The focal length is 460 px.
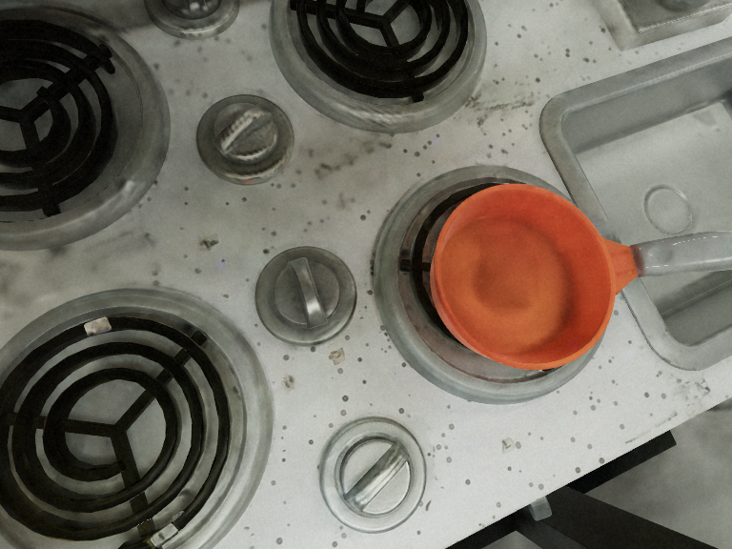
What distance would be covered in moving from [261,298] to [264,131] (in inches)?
3.59

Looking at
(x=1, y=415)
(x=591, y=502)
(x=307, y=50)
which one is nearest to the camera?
(x=1, y=415)

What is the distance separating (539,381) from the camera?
0.781 feet

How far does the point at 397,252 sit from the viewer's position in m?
0.243

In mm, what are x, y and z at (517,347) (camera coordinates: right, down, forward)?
(76, 37, 231)

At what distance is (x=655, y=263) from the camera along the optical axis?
8.58 inches

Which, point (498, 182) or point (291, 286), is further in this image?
point (498, 182)

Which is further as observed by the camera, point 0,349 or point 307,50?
point 307,50

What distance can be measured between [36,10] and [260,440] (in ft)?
0.840

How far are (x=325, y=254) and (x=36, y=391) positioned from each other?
0.470 ft

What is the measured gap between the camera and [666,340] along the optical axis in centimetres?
26.2

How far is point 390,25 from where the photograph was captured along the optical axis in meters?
0.273

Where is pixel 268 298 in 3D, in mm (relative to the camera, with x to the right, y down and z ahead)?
(-50, 12, 235)

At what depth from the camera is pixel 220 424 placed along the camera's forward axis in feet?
0.675

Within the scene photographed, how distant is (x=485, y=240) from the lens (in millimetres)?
241

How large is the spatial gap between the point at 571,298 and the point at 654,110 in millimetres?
215

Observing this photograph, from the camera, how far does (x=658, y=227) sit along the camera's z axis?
362 mm
